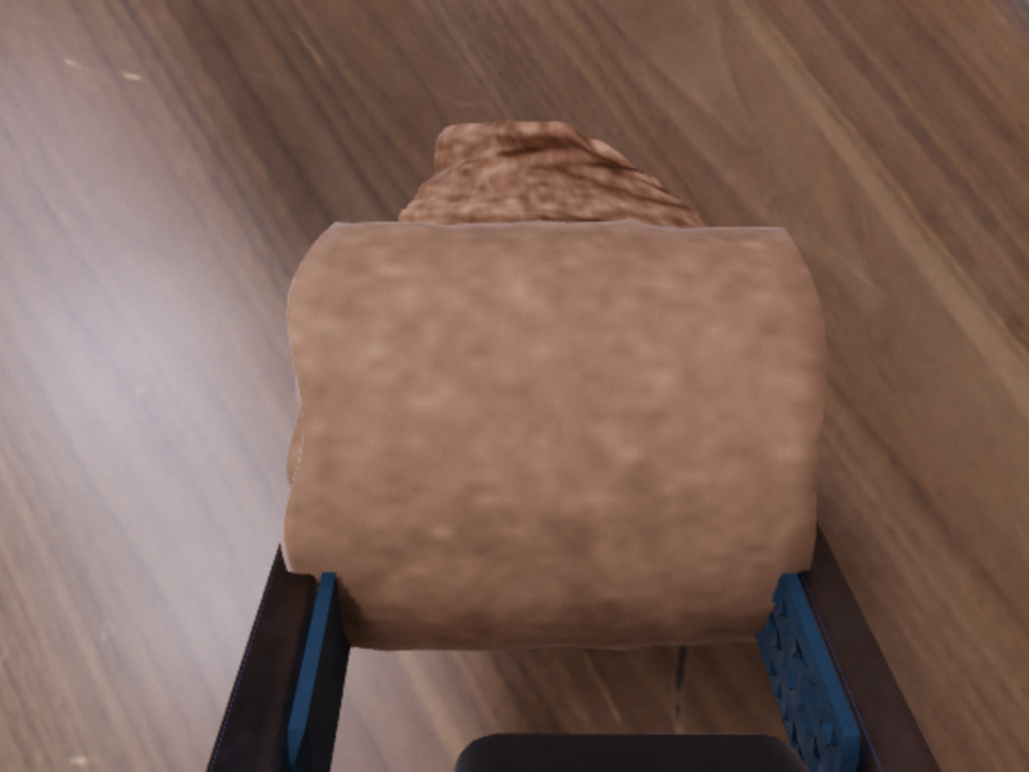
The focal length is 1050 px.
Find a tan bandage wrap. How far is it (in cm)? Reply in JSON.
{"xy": [438, 454], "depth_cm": 14.2}
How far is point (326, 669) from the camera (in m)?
0.139
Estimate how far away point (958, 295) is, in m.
0.288
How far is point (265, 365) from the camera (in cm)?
28.2
